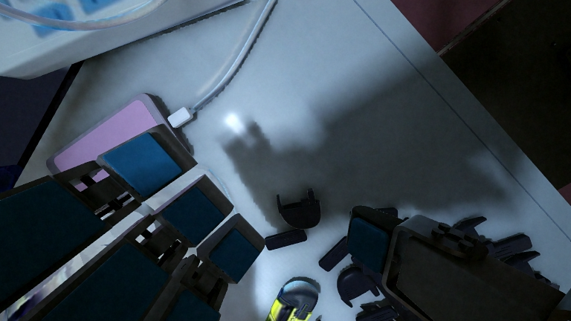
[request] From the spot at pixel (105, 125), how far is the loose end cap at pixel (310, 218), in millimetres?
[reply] Roughly 198mm in a straight line.
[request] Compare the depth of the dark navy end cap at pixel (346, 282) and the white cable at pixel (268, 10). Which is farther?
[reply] Probably the dark navy end cap.
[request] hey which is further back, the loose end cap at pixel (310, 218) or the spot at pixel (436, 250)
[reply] The loose end cap at pixel (310, 218) is further away.
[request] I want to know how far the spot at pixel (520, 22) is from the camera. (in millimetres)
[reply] Maybe 435mm.
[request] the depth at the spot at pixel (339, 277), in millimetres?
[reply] It's roughly 175mm from the lens.
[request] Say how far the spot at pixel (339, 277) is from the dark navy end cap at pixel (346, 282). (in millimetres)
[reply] Around 7mm, point to point.
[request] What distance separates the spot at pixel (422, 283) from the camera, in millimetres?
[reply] It's 71mm away.
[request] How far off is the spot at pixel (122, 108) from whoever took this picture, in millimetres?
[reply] I'd say 152mm.
